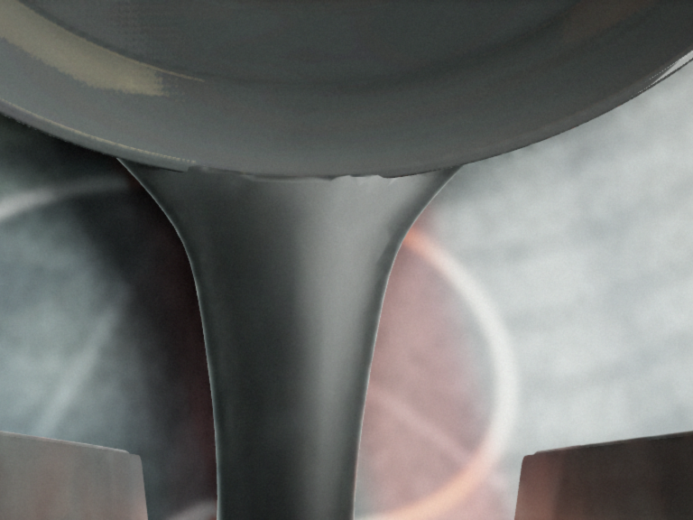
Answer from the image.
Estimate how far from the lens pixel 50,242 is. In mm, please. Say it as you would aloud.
one hundred thirty-two millimetres
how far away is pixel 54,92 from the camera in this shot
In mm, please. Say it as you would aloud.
one hundred eighteen millimetres
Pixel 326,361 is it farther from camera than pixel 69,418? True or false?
false
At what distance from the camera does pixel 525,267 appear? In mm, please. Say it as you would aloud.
one hundred thirty-seven millimetres
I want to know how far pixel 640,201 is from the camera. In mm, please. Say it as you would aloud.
one hundred thirty-nine millimetres
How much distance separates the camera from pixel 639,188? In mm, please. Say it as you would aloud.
one hundred thirty-nine millimetres
